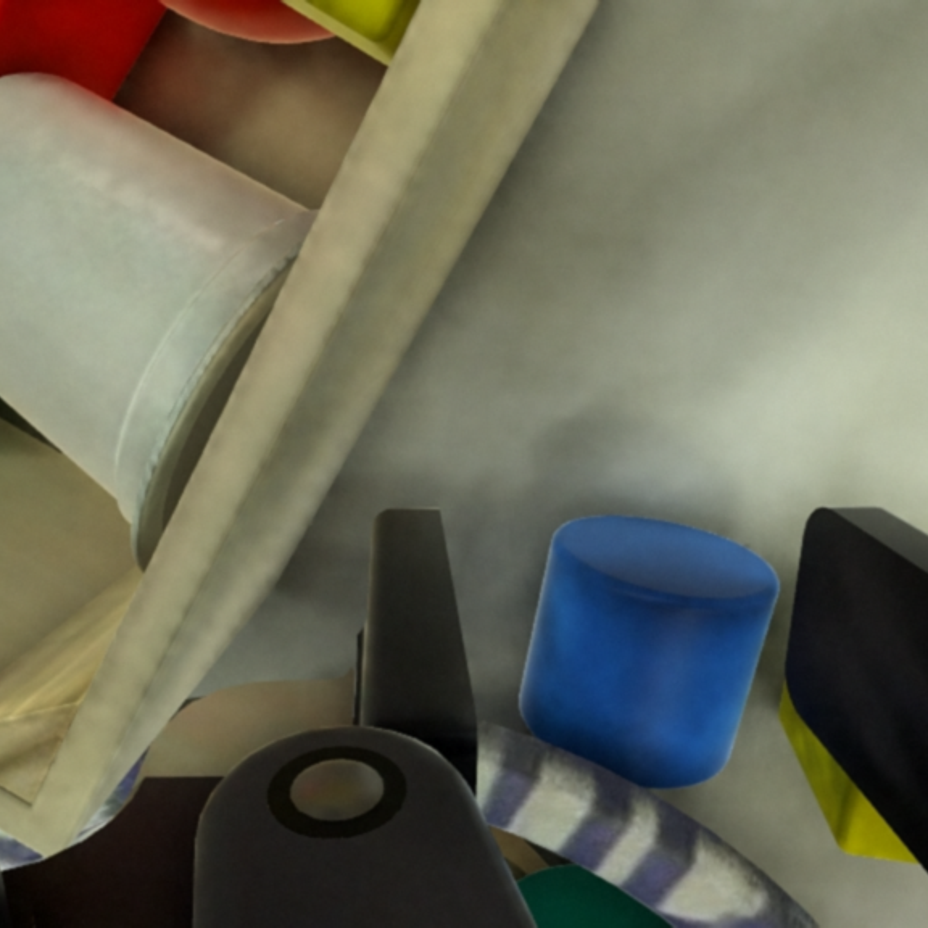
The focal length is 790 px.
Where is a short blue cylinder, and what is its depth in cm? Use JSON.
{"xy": [621, 659], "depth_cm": 9.6}
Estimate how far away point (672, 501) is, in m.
0.117
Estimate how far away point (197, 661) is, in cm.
9.0
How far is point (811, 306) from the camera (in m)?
0.106
